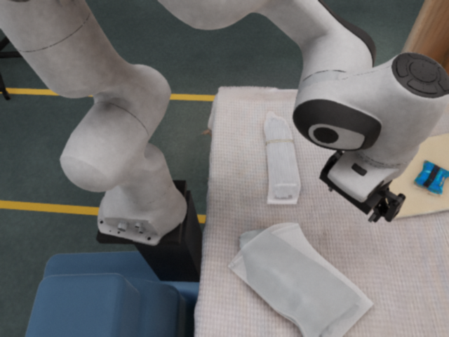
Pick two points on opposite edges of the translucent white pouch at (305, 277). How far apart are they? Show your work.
Real span ≈ 15.7 cm
Opposite edges: (275, 309), (324, 259)
Span in pixels = √((324 - 275)² + (309 - 259)²) = 70 px
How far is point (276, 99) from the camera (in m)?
1.114
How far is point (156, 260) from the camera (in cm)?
102.7
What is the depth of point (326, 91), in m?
0.436
